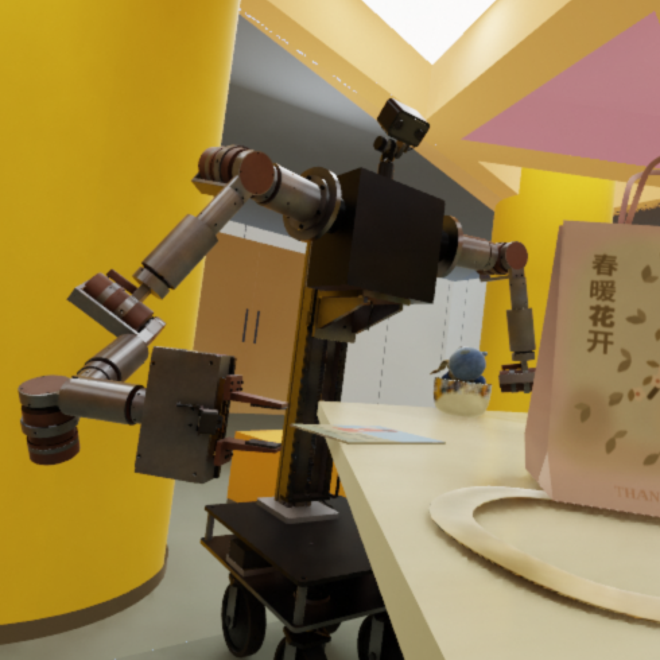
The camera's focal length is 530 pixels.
Q1. How far apart, point to point, are the blue plush toy at pixel (473, 358) and the bowl at pixel (461, 404)?
(A) 1.0 cm
(B) 4.2 cm
(C) 2.0 cm
(D) 8.7 cm
A1. (D)

Q2. Looking at this photo, what's the depth of the spot at (367, 179)?
(A) 61.3 cm
(B) 123.4 cm
A2. (B)

Q3. Tell me how far into the scene the bowl at pixel (461, 404) sits, measured from the camera.
(A) 95.5 cm
(B) 43.0 cm
(C) 64.1 cm
A3. (A)

Q4. distance from camera to the white canvas tote bag at pixel (464, 527)?
(A) 26.9 cm
(B) 13.8 cm
A4. (A)

